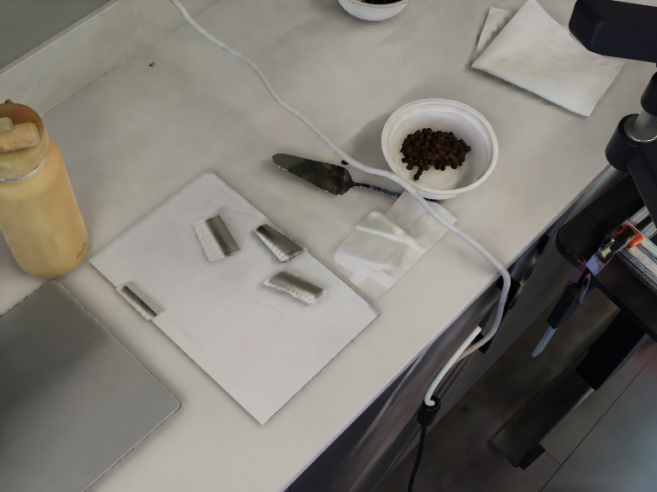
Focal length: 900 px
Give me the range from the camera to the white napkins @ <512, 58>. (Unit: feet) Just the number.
4.3

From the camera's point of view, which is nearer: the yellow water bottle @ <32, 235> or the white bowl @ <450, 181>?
yellow water bottle

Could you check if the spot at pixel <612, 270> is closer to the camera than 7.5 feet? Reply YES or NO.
YES

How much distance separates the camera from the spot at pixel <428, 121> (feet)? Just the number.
4.0

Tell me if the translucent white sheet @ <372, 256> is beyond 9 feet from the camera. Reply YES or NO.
NO

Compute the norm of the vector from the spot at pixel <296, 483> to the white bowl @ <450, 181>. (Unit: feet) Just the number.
1.5

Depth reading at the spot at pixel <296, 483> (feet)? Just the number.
3.6

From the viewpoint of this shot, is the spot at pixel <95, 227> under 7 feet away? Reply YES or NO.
YES

